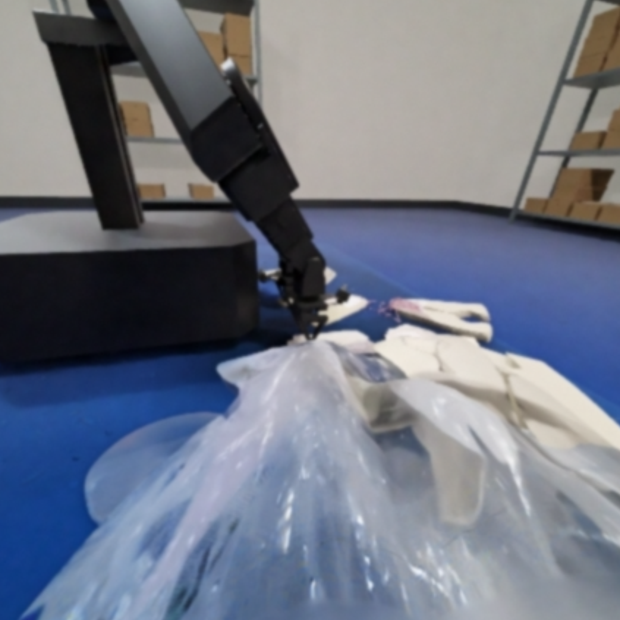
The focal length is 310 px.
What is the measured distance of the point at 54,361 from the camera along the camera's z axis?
69.1cm

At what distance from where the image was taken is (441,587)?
0.812 ft

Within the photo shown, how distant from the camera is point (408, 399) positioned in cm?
49.0

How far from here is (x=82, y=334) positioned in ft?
2.082

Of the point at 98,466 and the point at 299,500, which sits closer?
the point at 299,500

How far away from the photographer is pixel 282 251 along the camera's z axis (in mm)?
649

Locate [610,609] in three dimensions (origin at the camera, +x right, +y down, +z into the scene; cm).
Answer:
(28.0, 27.8, 23.9)

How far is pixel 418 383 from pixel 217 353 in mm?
474

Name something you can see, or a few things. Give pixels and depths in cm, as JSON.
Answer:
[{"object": "translucent plastic sheet", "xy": [200, 598], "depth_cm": 22.3}]

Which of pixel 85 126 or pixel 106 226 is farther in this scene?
pixel 106 226

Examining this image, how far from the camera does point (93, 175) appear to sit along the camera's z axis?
2.482ft

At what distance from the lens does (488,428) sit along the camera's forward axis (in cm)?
43.2

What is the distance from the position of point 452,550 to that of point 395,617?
9.4 cm

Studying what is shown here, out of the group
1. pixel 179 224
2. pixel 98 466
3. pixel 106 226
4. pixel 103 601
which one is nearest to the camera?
pixel 103 601

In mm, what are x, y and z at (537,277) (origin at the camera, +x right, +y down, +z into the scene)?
(1054, -112, 1516)

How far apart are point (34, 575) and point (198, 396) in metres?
0.340

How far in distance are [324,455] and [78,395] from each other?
0.527 metres

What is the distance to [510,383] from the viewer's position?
584 millimetres
